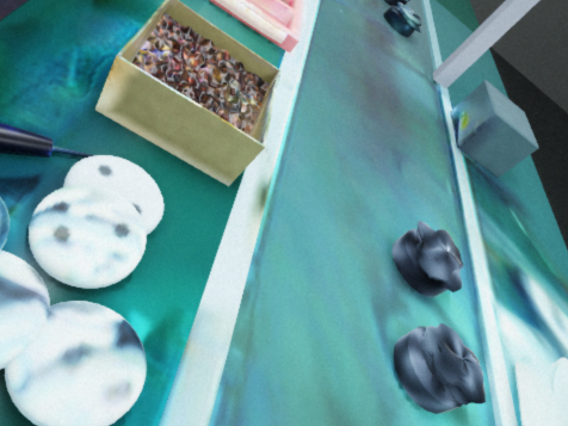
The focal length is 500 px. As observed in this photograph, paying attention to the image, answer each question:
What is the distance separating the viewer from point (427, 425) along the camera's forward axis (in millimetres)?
517

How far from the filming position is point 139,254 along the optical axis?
39.5cm

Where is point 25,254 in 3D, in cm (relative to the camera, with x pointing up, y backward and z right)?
(-3.1, -36.6, -18.9)

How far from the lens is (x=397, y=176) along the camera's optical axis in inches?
31.98

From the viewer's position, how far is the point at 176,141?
50.7cm

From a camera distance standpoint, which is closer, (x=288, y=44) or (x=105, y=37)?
(x=105, y=37)

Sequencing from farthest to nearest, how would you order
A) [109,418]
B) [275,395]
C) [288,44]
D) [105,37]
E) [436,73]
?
1. [436,73]
2. [288,44]
3. [105,37]
4. [275,395]
5. [109,418]

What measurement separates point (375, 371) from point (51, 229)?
0.34 metres

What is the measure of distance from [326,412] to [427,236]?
29.1 cm

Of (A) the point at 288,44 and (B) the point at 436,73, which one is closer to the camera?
(A) the point at 288,44

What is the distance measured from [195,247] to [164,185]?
2.83 inches

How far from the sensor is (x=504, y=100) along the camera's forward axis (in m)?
1.05

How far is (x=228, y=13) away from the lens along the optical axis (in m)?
0.78

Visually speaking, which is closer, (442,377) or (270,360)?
(270,360)

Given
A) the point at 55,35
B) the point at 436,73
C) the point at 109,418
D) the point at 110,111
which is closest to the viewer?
the point at 109,418

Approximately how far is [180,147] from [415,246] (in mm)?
328

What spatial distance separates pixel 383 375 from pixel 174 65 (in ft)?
1.33

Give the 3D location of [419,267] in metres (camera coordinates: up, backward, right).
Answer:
(-0.069, -0.628, 0.170)

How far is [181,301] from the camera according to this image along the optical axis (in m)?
0.42

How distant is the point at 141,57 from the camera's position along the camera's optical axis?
1.780 feet

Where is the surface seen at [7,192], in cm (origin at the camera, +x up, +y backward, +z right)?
(1.6, -38.7, -21.4)

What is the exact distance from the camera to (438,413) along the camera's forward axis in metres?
0.53
